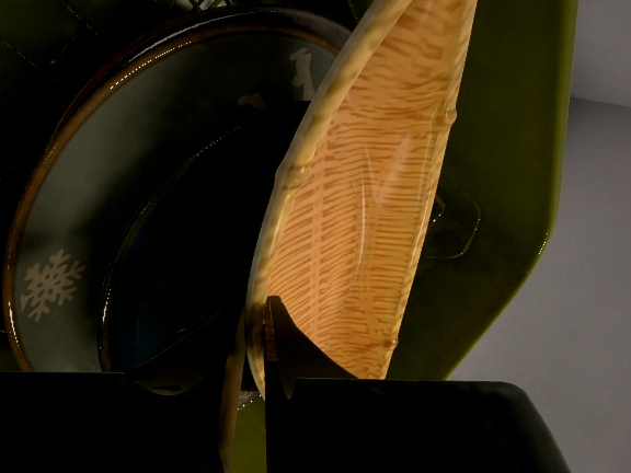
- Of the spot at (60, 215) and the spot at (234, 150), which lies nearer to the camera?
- The spot at (60, 215)
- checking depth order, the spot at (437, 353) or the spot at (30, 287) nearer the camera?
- The spot at (30, 287)
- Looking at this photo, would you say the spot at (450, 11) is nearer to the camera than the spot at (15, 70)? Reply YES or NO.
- YES
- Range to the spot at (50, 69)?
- About 0.165 meters
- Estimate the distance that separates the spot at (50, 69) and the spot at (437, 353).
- About 0.320 meters
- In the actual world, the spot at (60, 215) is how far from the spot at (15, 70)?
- About 0.096 meters
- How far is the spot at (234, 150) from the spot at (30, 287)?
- About 0.091 meters
